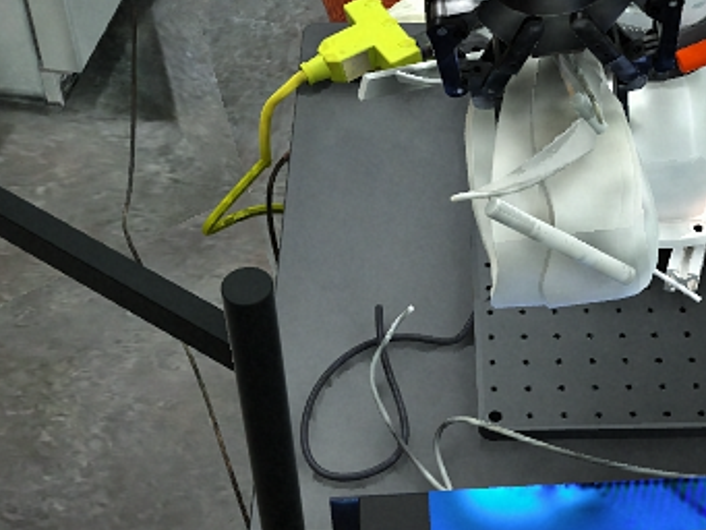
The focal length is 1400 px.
how far is the yellow cord at [216, 218] from point [59, 301] in real life
Round it. Spell it out. Answer: Eighty-seven centimetres
Camera-to-yellow cord at [216, 218] range? Round it. Spell it out. Answer: One hundred thirty-six centimetres
distance from camera to the yellow power outlet block at [373, 42]? Round it. Spell it out. Answer: One hundred thirty centimetres
Estimate depth: point [353, 69]. Round it. Spell it out. Answer: One hundred thirty centimetres
Say the depth of point [297, 290]. Round it. Spell it out. Answer: One hundred fourteen centimetres
Identify whichever of point [605, 34] and point [305, 311] lies farther from the camera. Answer: Point [305, 311]
What depth would a depth sensor at the camera report for point [305, 139]? Round it. Spell it out. Answer: One hundred twenty-seven centimetres
At what distance from the camera does point [344, 274] appear? Round it. Spell it out. Answer: One hundred fifteen centimetres
